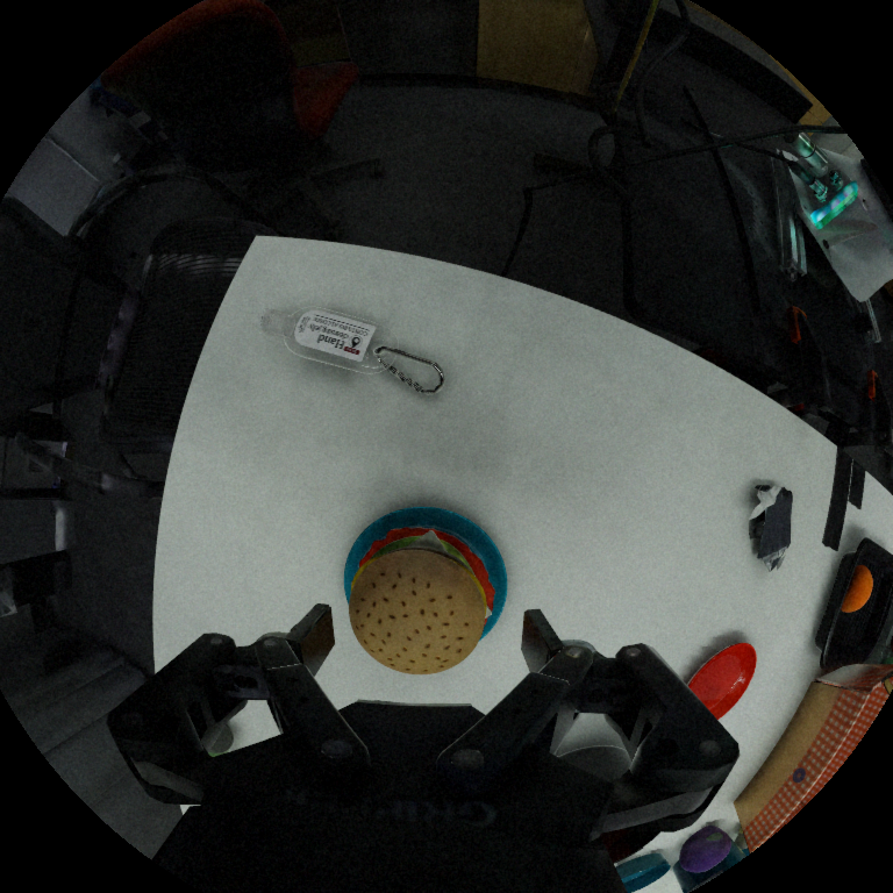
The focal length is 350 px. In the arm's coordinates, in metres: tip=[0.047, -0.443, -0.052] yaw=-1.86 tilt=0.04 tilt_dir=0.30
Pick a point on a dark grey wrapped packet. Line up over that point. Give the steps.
Dark grey wrapped packet: at (776, 516)
Where the gripper would land: (430, 607)
Offset right in the picture ~ 0.276 m
Offset up in the picture ~ 0.024 m
Picture right, in the arm's axes = (cos(yaw), sin(yaw)) = (cos(-1.86), sin(-1.86)) = (-0.285, -0.958)
Picture up, in the arm's axes = (-sin(yaw), cos(yaw)) = (0.958, -0.285)
Move = offset right * picture right + offset up * picture up = 0.276 * (-0.285, -0.958) + 0.024 * (0.958, -0.285) = (-0.056, -0.271) m
Goal = tip + move = (0.047, -0.443) + (-0.056, -0.271) = (-0.009, -0.714) m
Length of the move = sqrt((-0.056)**2 + (-0.271)**2) = 0.277 m
Lined up before the move (within 0.02 m)? 0.277 >= 0.02, so no
